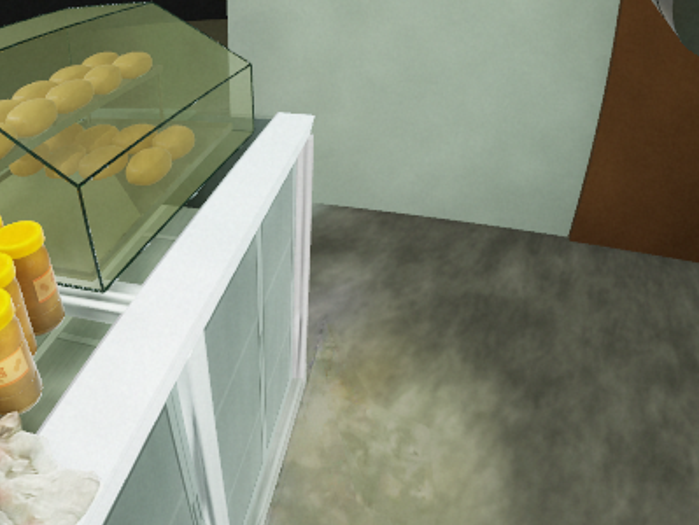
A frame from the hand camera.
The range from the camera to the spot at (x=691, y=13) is 0.117 m.
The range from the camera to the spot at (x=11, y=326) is 0.399 m.
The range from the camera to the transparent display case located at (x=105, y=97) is 0.648 m.
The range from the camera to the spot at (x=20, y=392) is 0.416 m.
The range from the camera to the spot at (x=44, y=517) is 0.336 m.
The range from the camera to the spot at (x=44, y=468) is 0.373 m.
